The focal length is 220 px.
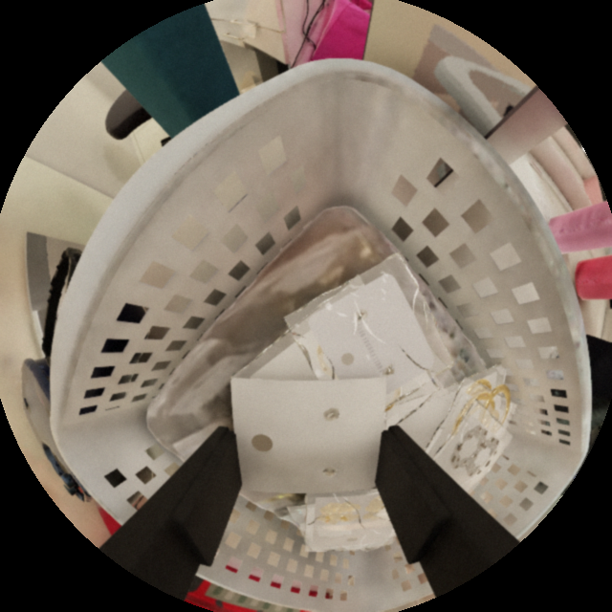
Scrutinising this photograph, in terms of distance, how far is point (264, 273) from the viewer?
0.274 feet

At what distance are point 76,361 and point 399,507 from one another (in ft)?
0.318

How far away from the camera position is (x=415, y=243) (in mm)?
72

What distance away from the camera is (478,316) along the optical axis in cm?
6.9

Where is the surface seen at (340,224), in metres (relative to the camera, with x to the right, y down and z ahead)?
(0.013, -0.030, 0.077)

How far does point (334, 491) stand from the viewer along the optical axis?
58 millimetres

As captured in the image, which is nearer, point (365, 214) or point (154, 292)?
point (154, 292)

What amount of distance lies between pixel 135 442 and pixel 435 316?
155mm

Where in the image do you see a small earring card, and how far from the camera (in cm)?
(385, 324), 7.0 cm

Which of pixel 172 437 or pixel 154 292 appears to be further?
pixel 172 437

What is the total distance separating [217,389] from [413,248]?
94 mm

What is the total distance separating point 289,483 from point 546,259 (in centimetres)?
10.2

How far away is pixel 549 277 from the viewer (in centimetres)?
3.3

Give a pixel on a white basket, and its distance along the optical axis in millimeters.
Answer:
[341,122], 46 millimeters

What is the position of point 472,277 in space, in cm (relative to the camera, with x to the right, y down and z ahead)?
(5.7, -1.0, 6.0)

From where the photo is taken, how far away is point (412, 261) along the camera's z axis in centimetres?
8.1

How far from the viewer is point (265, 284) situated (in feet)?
0.262

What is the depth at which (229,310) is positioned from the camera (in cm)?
8.6
